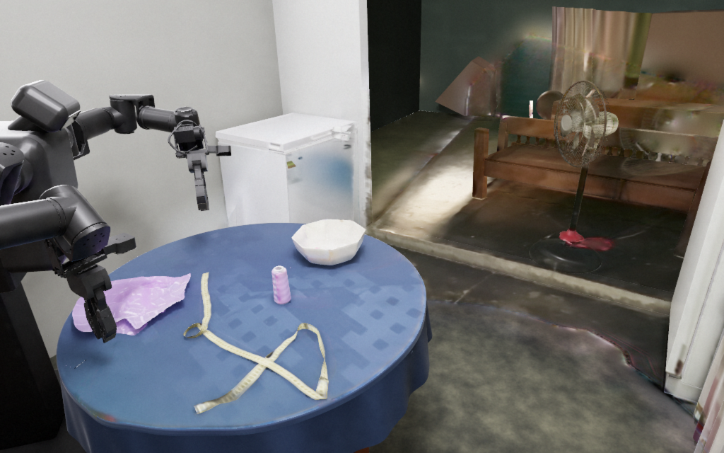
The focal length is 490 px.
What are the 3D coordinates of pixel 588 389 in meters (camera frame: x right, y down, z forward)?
(0.951, 0.684, 2.069)

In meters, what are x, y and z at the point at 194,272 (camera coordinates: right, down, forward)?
(-0.532, 0.147, 1.563)

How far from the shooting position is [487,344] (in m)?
2.352

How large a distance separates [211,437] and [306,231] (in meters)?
0.810

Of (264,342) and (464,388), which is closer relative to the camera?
(264,342)

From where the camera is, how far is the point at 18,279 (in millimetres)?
1313

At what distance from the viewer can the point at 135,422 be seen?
101.3 centimetres

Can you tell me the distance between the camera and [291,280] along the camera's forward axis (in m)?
1.504

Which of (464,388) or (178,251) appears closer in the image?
(178,251)

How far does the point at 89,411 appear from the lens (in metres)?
1.050

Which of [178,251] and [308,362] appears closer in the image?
[308,362]

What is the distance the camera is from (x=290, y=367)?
1150mm

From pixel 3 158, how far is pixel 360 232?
0.983 metres

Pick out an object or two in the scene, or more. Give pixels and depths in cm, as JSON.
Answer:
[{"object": "white panel", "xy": [699, 280], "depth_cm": 180.5}, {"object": "chest freezer lid", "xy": [290, 124], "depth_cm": 299.2}, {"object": "lilac thread spool", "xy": [282, 289], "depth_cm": 136.4}, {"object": "white octagonal bowl", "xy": [322, 235], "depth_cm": 171.5}, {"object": "yellow measuring tape", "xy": [253, 374], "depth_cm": 112.8}]

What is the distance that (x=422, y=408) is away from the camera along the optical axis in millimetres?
2001

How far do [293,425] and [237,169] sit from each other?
6.728ft

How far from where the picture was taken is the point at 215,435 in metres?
1.001

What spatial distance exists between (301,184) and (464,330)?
1.174m
